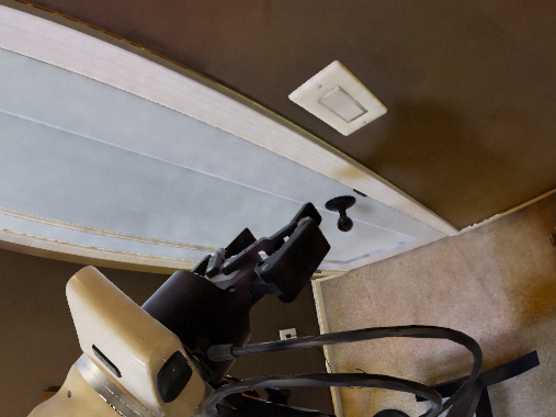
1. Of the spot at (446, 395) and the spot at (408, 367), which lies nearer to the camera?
The spot at (446, 395), I think.
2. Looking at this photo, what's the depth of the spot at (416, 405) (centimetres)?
Looks like 106.6 cm.
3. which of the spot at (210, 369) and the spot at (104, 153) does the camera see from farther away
The spot at (104, 153) sits farther back.
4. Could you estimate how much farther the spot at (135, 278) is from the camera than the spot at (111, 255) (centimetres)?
Roughly 21.7 cm.
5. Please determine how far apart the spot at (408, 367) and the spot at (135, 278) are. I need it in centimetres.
That's roughly 133.8 cm.
